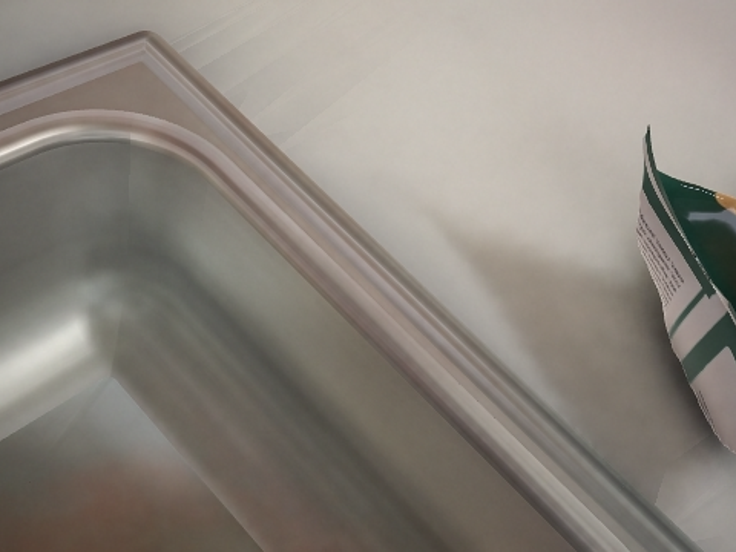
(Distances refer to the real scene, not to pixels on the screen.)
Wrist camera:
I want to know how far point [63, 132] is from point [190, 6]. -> 9.9 cm.
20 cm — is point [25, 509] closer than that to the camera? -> Nope.
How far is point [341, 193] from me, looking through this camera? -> 36.1 cm.
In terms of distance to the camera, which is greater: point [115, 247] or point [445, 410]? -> Point [115, 247].
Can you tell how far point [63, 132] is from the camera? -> 34.8 cm.
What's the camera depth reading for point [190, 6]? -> 40.9 cm.
